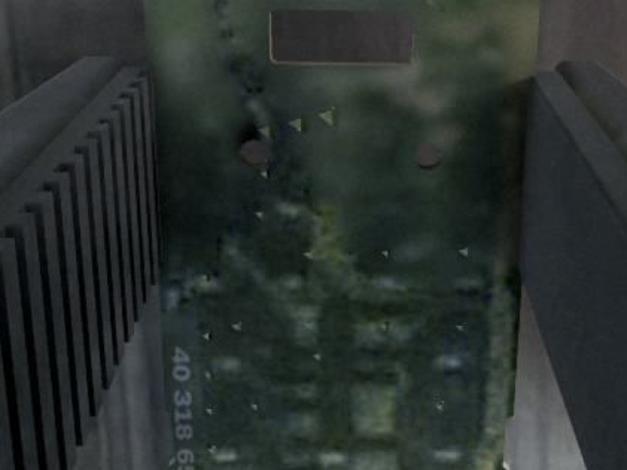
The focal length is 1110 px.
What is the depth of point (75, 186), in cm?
7.8
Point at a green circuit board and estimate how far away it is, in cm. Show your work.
Location: (395, 293)
Opposite edges: (162, 256), (519, 256)
Span in pixels = 519 - 162 = 357 px
Physical span ~ 3.6 cm
Depth = focal length * physical span / span in pixels = 1110 * 3.6 / 357 = 11.2 cm
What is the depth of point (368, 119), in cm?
10.7
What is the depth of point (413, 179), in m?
0.109
